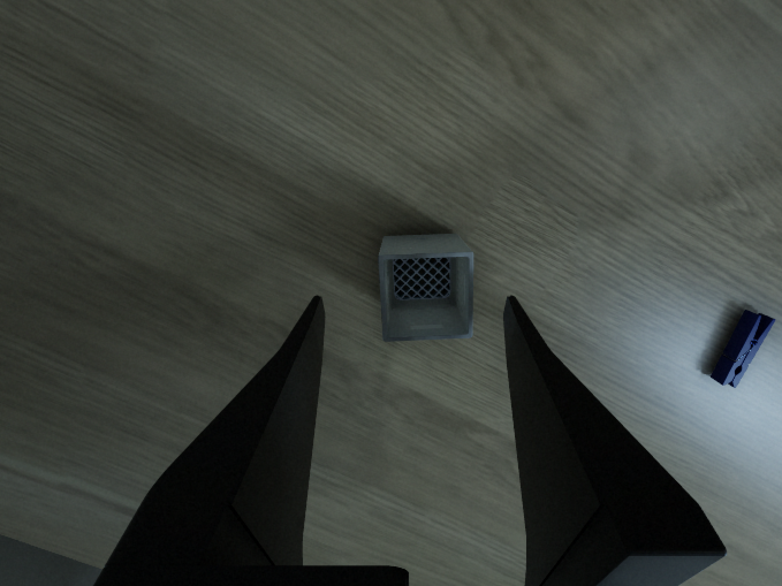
How wide must the gripper open to fit around the white crate at (399, 312)?
39 mm
